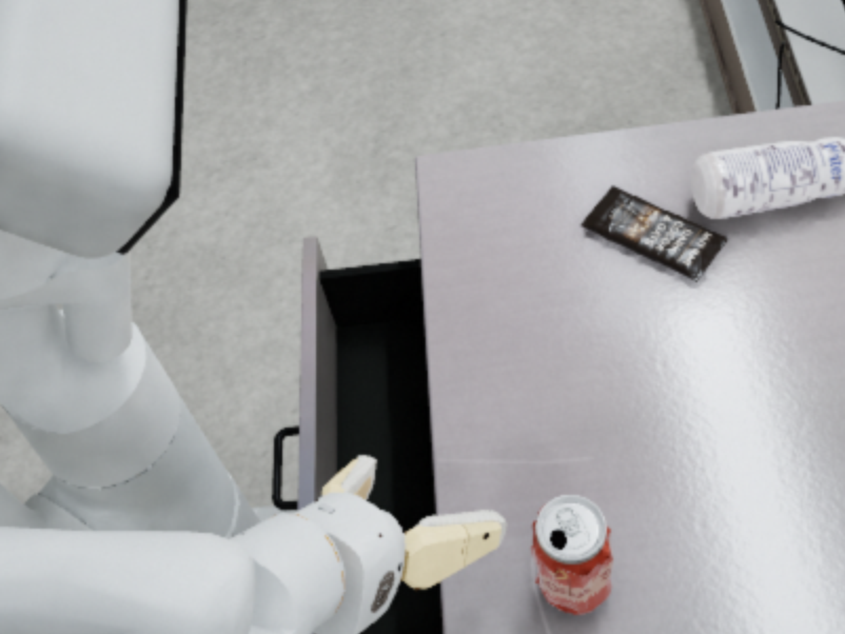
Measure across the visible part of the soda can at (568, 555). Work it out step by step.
Real size ≈ 6.2 cm
Opposite edges: (531, 555), (613, 555)
Size in pixels = 613 - 531 = 82 px
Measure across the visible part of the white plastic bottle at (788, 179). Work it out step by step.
Real size ≈ 6.4 cm
Opposite edges: (783, 141), (792, 206)
Size in pixels = √((792 - 783)² + (206 - 141)²) = 66 px
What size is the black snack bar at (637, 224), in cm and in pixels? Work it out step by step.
Real size ≈ 13.0 cm
Opposite edges: (596, 205), (712, 259)
Size in pixels = √((712 - 596)² + (259 - 205)²) = 128 px
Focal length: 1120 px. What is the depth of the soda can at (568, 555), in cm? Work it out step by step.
Depth = focal length · real size / size in pixels = 1120 · 6.2 / 82 = 84.7 cm
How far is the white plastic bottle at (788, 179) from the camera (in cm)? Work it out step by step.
Depth = focal length · real size / size in pixels = 1120 · 6.4 / 66 = 108.6 cm
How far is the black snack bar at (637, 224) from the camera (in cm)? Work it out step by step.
Depth = focal length · real size / size in pixels = 1120 · 13.0 / 128 = 113.8 cm
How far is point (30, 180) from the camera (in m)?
0.626
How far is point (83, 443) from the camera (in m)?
0.972
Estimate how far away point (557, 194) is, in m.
1.177
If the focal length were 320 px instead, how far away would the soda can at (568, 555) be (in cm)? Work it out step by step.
Depth = focal length · real size / size in pixels = 320 · 6.2 / 82 = 24.2 cm
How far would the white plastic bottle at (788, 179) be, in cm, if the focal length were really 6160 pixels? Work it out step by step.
Depth = focal length · real size / size in pixels = 6160 · 6.4 / 66 = 597.3 cm
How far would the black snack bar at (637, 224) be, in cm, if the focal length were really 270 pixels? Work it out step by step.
Depth = focal length · real size / size in pixels = 270 · 13.0 / 128 = 27.4 cm
